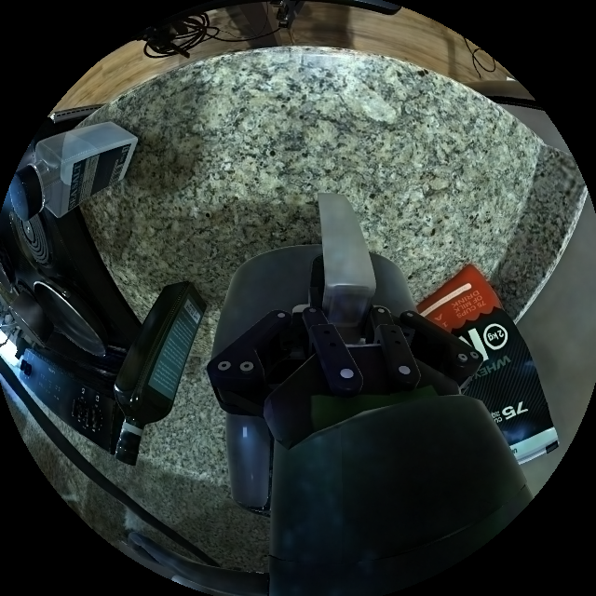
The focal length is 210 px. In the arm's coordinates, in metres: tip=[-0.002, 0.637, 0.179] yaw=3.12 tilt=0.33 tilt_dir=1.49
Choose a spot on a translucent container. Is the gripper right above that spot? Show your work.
Translucent container: pixel (101, 159)
Spot straight below the gripper: (323, 225)
Error right in the picture: about -0.252 m
Error up in the picture: about 0.136 m
Picture right, in the arm's axes = (cos(yaw), sin(yaw)) = (cos(3.12), sin(3.12)) = (-1.000, 0.022)
Picture up, in the arm's axes = (-sin(yaw), cos(yaw)) = (-0.022, -1.000)
Move = error right * picture right + error up * picture up = -0.252 * (-1.000, 0.022) + 0.136 * (-0.022, -1.000) = (0.249, -0.142) m
Goal = tip + move = (-0.002, 0.637) + (0.249, -0.142) = (0.247, 0.495) m
Distance to move = sqrt(0.249^2 + (-0.142)^2) = 0.287 m
Lined up (within 0.02 m)? 0.287 >= 0.02, so no
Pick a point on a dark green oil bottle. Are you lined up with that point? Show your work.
Dark green oil bottle: pixel (181, 302)
Spot straight below the gripper: (323, 225)
Error right in the picture: about -0.217 m
Error up in the picture: about -0.104 m
Picture right, in the arm's axes = (cos(yaw), sin(yaw)) = (cos(3.12), sin(3.12)) = (-1.000, 0.022)
Picture up, in the arm's axes = (-sin(yaw), cos(yaw)) = (-0.022, -1.000)
Move = error right * picture right + error up * picture up = -0.217 * (-1.000, 0.022) + (-0.104) * (-0.022, -1.000) = (0.219, 0.099) m
Goal = tip + move = (-0.002, 0.637) + (0.219, 0.099) = (0.217, 0.736) m
Distance to move = sqrt(0.219^2 + 0.099^2) = 0.240 m
Lined up (within 0.02 m)? 0.240 >= 0.02, so no
